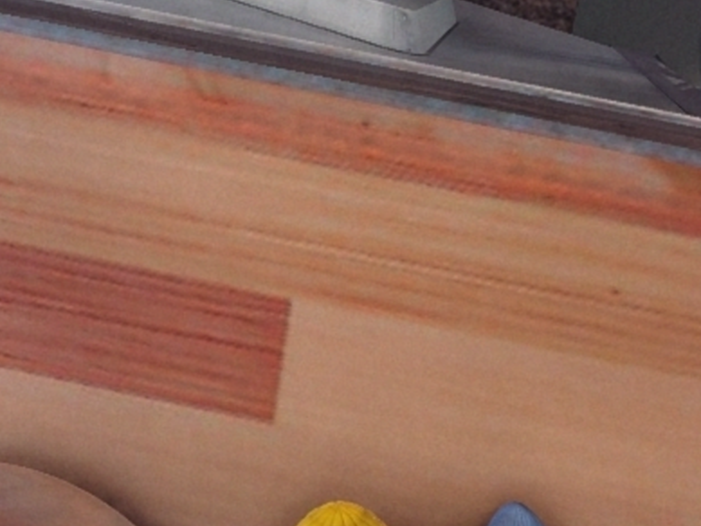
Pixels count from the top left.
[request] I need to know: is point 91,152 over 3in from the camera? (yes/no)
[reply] yes
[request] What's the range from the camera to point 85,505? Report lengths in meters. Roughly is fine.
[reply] 0.21m
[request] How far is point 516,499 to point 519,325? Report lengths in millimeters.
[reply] 41mm
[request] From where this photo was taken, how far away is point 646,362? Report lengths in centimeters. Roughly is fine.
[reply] 19cm
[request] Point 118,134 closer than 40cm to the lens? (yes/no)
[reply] yes
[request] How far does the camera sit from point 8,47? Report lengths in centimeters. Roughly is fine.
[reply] 19cm
